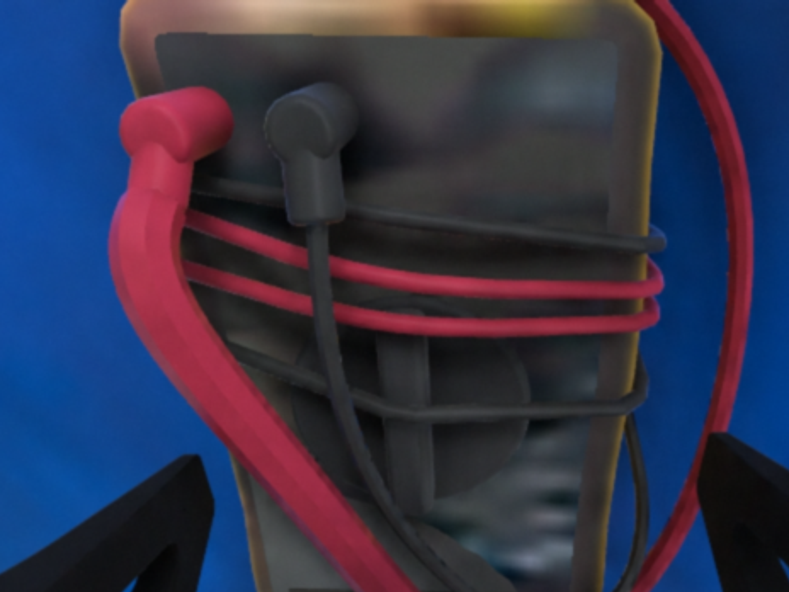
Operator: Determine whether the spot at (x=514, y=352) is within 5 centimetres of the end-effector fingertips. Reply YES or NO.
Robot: YES
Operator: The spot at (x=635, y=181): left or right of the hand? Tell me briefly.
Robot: Right, I think.
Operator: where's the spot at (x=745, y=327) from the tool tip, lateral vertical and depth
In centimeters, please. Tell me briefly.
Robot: Head 6.0 centimetres to the right, 1.4 centimetres up and 2.6 centimetres forward.
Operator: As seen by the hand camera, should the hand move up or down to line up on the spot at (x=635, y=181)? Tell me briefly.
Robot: In the picture, up.
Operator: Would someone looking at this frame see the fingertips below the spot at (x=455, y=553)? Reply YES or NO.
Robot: NO.
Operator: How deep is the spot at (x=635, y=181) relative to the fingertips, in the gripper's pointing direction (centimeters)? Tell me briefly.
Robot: 1.1 centimetres from the fingertips.
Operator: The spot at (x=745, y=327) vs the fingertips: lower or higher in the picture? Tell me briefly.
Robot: In the picture, the spot at (x=745, y=327) appears higher than the fingertips.
